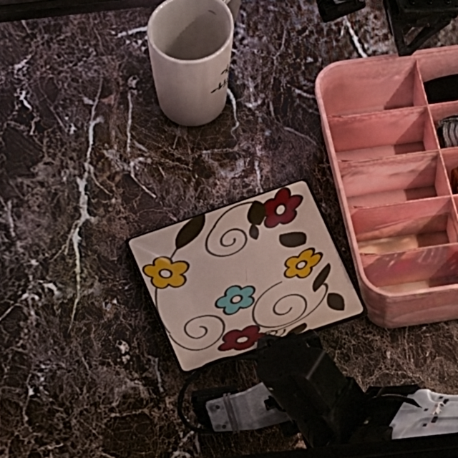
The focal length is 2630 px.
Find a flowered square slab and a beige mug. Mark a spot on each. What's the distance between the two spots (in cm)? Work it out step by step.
Flowered square slab: pixel (271, 243), depth ≈ 280.3 cm
Beige mug: pixel (187, 45), depth ≈ 292.4 cm
Offset across the image ≈ 23.5 cm
Depth offset = 292.4 - 280.3 = 12.1 cm
Total distance = sqrt(offset across the image^2 + depth offset^2) = sqrt(23.5^2 + 12.1^2) = 26.4 cm
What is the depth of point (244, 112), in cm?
294.0
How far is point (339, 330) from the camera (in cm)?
278.0
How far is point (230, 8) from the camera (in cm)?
291.9
